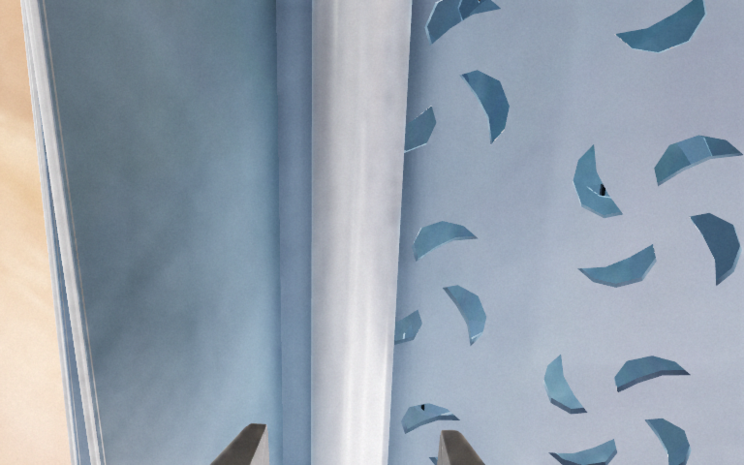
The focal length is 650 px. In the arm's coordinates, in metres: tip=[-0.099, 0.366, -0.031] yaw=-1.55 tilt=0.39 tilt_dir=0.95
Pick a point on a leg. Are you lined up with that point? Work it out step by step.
Leg: pixel (346, 427)
Going straight down, the gripper lands at: (402, 382)
Offset right in the picture: about -0.006 m
Offset up in the picture: about -0.004 m
Picture right, in the arm's axes = (cos(yaw), sin(yaw)) = (cos(-1.55), sin(-1.55)) = (0.021, -1.000)
Picture up, in the arm's axes = (-sin(yaw), cos(yaw)) = (1.000, 0.021)
Move = offset right * picture right + offset up * picture up = -0.006 * (0.021, -1.000) + (-0.004) * (1.000, 0.021) = (-0.004, 0.006) m
Goal = tip + move = (-0.099, 0.366) + (-0.004, 0.006) = (-0.103, 0.372) m
Distance to move = sqrt((-0.004)^2 + 0.006^2) = 0.007 m
Lined up (within 0.02 m)? 0.007 < 0.02, so yes
